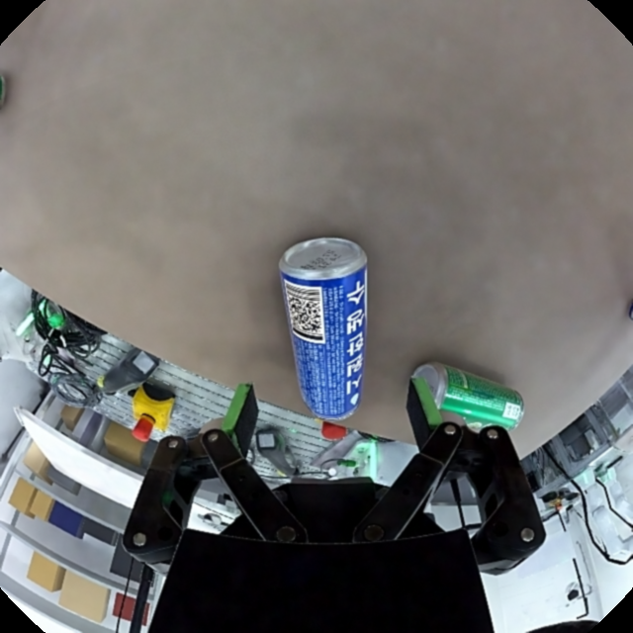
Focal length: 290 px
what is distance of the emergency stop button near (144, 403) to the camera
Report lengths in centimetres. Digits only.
43.4
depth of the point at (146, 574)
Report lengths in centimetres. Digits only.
26.8
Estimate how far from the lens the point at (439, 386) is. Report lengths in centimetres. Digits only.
21.6
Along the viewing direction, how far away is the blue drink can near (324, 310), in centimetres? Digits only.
15.8
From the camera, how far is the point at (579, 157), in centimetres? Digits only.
13.2
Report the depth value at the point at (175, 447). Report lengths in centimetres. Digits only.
10.3
